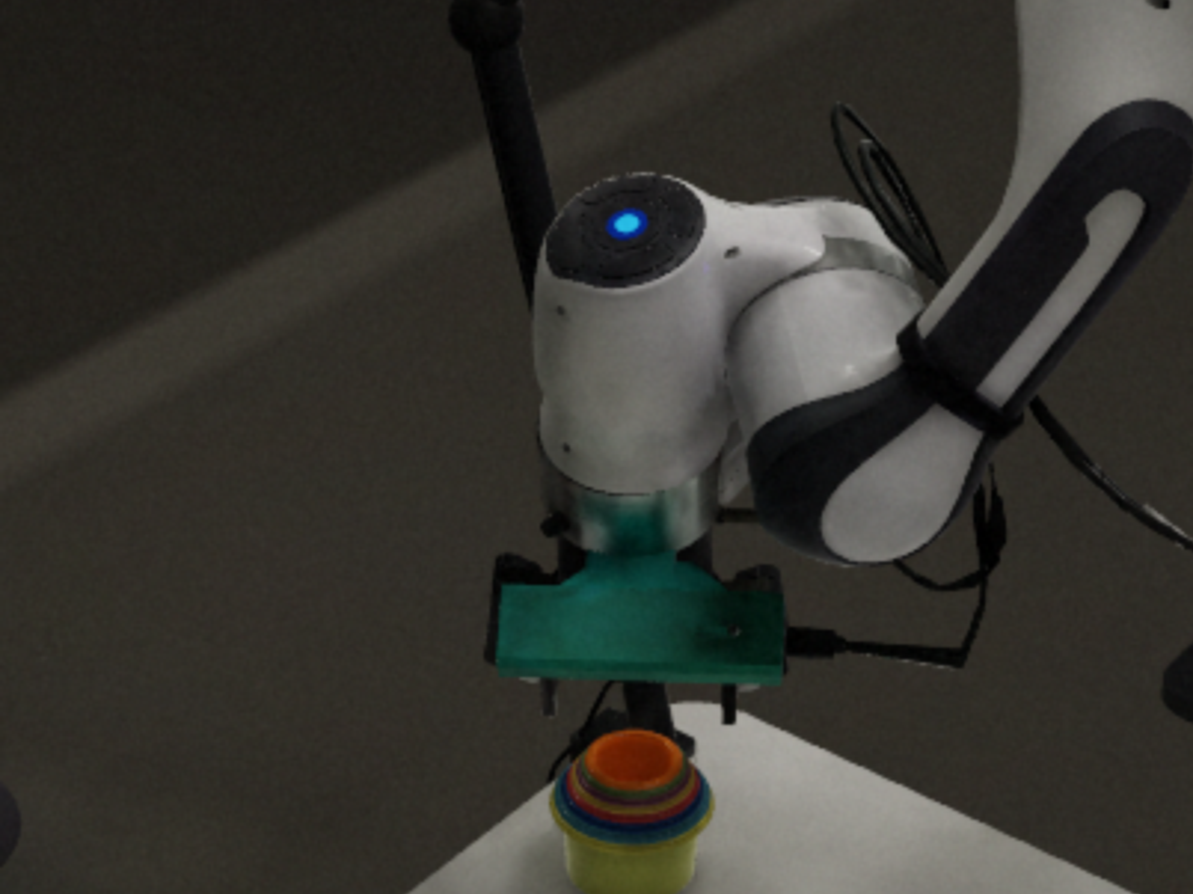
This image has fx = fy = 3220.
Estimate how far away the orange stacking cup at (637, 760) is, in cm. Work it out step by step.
Real span ≈ 5.0 cm
Endpoints: (585, 760), (681, 760)
Apparent span = 681 − 585 = 96 px
Depth = focal length × real span ÷ apparent span = 3220 × 5.0 ÷ 96 = 167.7 cm
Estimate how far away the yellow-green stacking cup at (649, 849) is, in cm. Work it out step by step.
Real span ≈ 7.0 cm
Endpoints: (564, 845), (697, 852)
Apparent span = √((697 − 564)² + (852 − 845)²) = 133 px
Depth = focal length × real span ÷ apparent span = 3220 × 7.0 ÷ 133 = 169.5 cm
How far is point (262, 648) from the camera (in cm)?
288.3
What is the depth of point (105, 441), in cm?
314.8
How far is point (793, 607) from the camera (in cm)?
299.9
